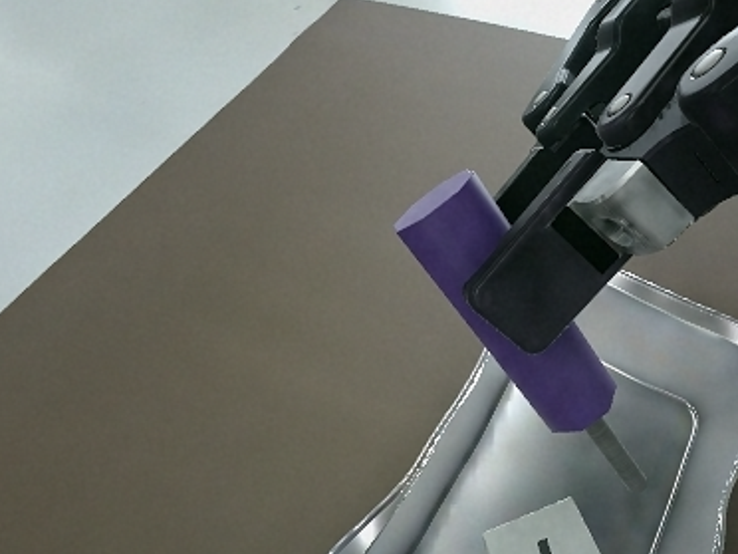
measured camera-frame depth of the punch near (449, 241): 3.8 inches.
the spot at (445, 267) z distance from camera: 3.9 inches.
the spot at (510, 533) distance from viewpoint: 5.3 inches.
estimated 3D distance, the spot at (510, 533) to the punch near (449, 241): 3.8 inches.
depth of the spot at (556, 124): 4.4 inches.
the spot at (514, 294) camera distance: 3.7 inches.
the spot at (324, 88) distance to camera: 19.2 inches.
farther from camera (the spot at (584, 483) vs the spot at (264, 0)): The spot at (264, 0).
